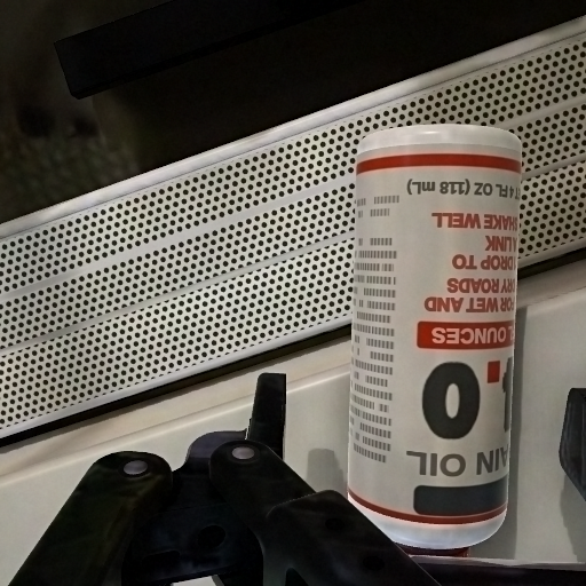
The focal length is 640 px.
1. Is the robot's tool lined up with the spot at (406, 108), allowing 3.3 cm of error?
Nope
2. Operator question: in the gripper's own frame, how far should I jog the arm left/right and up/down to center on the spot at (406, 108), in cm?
2.4 to the right, 7.4 up
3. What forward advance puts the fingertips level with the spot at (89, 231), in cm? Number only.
20.0
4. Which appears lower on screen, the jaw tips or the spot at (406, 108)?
The jaw tips
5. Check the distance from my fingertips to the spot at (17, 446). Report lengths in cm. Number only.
30.3
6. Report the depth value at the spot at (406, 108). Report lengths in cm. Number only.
34.9
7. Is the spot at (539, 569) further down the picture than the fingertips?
Yep
